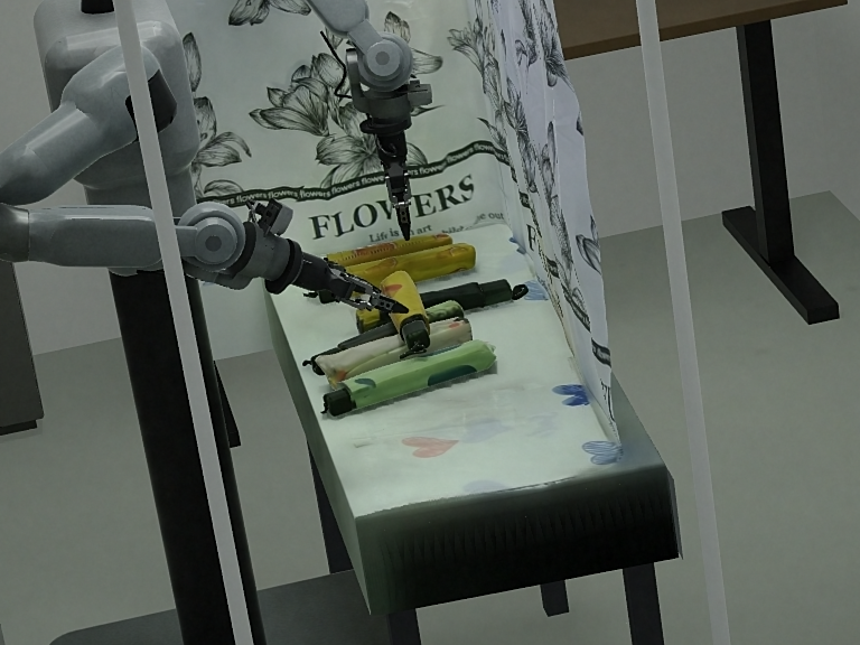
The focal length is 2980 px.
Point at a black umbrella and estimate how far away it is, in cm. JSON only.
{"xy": [410, 329], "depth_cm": 449.0}
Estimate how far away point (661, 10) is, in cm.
607.4
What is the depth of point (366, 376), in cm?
445.8
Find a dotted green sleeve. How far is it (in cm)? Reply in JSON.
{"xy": [361, 388], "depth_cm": 443.6}
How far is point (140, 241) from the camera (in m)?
4.001
